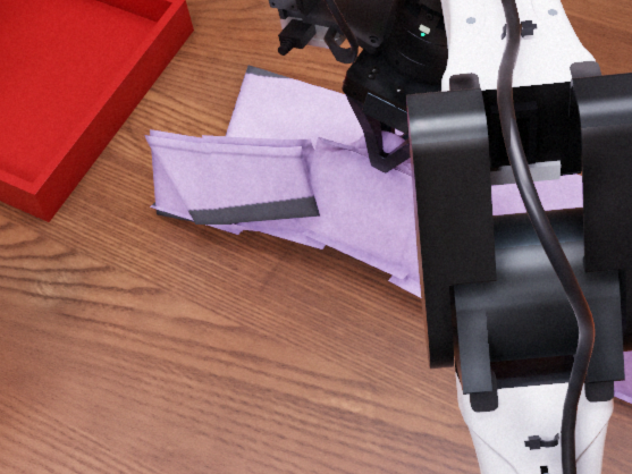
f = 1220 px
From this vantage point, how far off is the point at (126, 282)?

36.4 inches

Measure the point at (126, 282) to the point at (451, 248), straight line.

19.2 inches

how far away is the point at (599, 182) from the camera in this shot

18.4 inches

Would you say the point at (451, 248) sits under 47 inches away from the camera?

Yep

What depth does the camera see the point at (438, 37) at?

27.7 inches

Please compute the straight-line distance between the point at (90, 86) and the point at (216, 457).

13.9 inches

